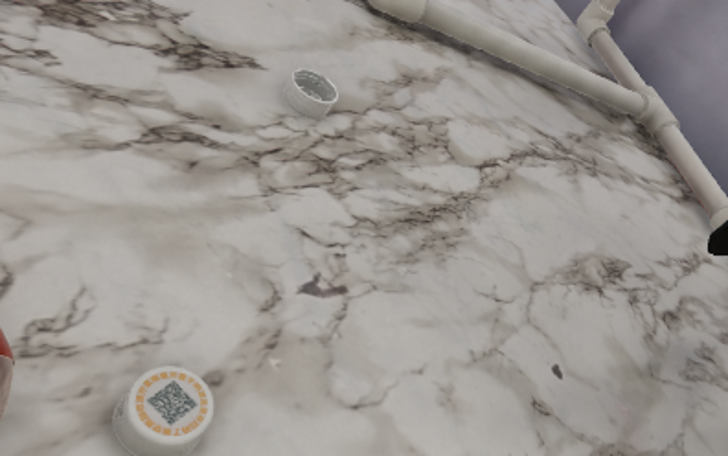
what depth is the white bottle cap at pixel (159, 418) at
Approximately 10.2 inches.

How far does the point at (219, 282) lie from the point of view of this shot?
Looks like 12.8 inches.

Say whether the point at (296, 383) sits closer to the lens than the point at (578, 330) does.
yes

Give the depth of the point at (427, 142) relative to the camera.
Looks like 19.4 inches.

What is the distance between the camera and the point at (342, 192)?
Somewhere near 16.1 inches.

need distance the point at (219, 282) to the white bottle cap at pixel (159, 418)
I get 3.1 inches.

Depth-wise, the point at (313, 341) or the point at (438, 197): which comes first?
That would be the point at (313, 341).

Please give distance of the point at (578, 330) from the point at (438, 197).
approx 4.8 inches

